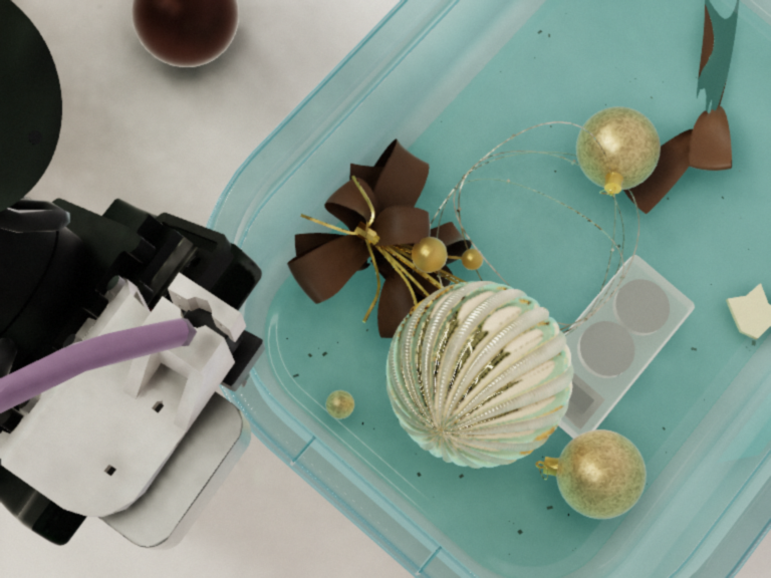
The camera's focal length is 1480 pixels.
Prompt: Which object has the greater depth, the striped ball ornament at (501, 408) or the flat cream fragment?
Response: I think the flat cream fragment.

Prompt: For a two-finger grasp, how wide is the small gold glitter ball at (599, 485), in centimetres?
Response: Close to 3.8 centimetres.

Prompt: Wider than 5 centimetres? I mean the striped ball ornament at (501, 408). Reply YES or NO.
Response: YES

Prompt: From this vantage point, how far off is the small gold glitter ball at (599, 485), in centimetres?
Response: Roughly 62.9 centimetres from the viewpoint.

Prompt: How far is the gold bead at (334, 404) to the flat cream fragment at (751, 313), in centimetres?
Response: The distance is about 20.4 centimetres.

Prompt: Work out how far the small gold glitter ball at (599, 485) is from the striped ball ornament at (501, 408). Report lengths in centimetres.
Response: roughly 6.7 centimetres

